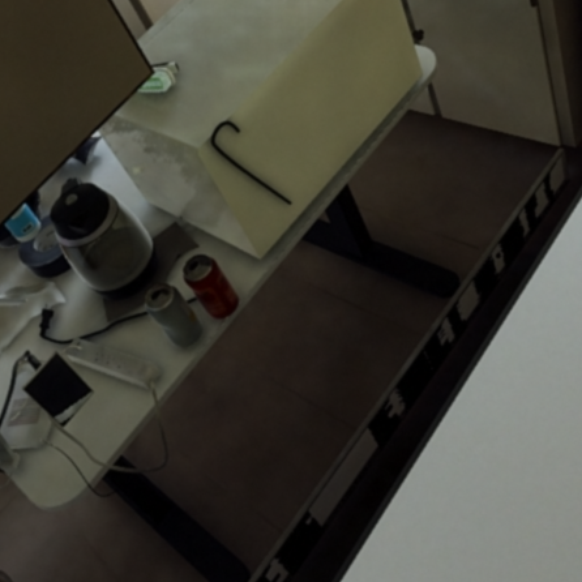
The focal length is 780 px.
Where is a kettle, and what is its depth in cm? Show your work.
Position in the image: (88, 227)
Edge pixels: (60, 193), (142, 285)
Span in the image = √((142 − 60)² + (285 − 193)²) = 123 px
Actual span ≈ 24.0 cm
Distance = focal length × actual span / span in the image = 780 × 24.0 / 123 = 152.2 cm
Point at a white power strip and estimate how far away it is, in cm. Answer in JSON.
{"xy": [108, 366], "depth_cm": 140.3}
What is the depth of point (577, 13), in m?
1.96
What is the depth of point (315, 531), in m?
1.79
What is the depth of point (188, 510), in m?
2.01
